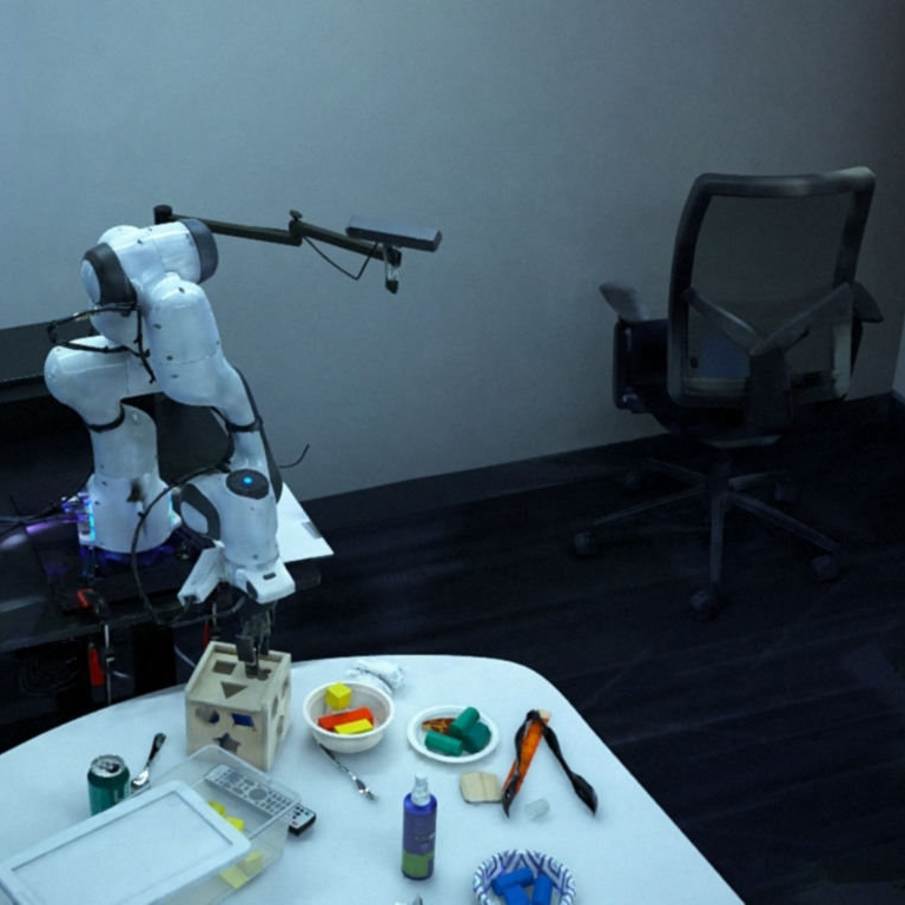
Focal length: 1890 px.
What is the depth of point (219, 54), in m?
4.386
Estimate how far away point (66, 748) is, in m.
3.141
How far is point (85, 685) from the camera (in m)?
4.338
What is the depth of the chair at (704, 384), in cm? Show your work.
True size: about 56.8 cm
Edges: (612, 376), (844, 398)
Size in the image = sqrt((844 - 612)^2 + (398 - 376)^2) = 233 px
Depth = focal length * true size / size in the image = 1890 * 56.8 / 233 = 460.7 cm
